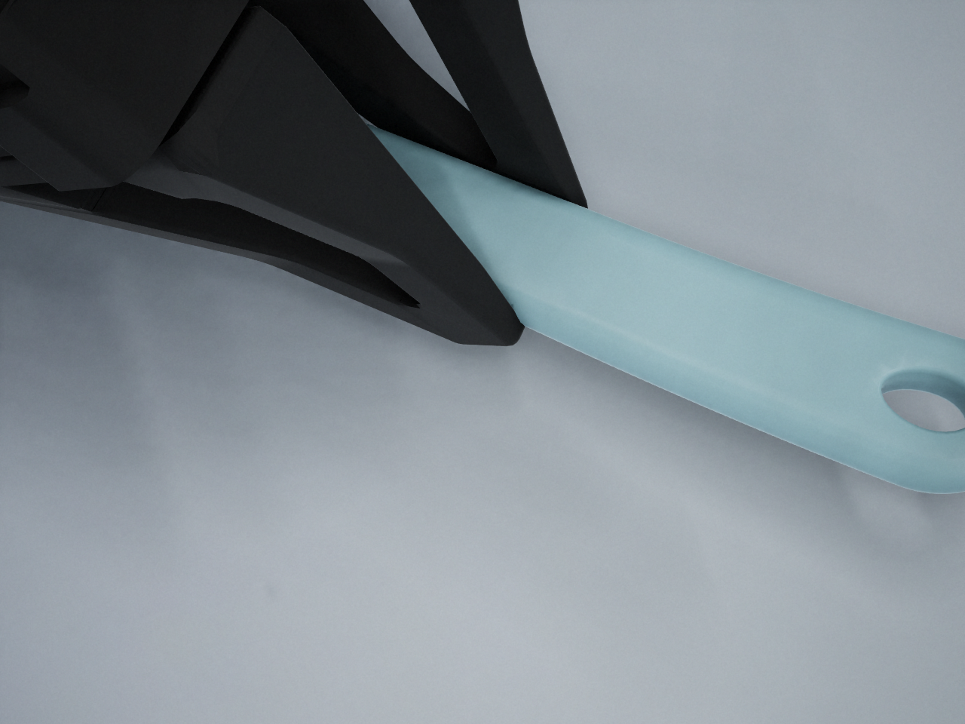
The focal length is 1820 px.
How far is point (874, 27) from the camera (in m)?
0.318
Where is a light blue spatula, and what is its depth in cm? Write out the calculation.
Pixel: (719, 364)
Opposite edges: (639, 378), (687, 246)
Span in pixels = sqrt((687 - 639)^2 + (378 - 246)^2) = 140 px
Actual span ≈ 2.0 cm
Distance from the camera = focal length * actual span / span in pixels = 1820 * 2.0 / 140 = 26.0 cm
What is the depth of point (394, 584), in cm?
28.6
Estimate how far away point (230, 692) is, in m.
0.280
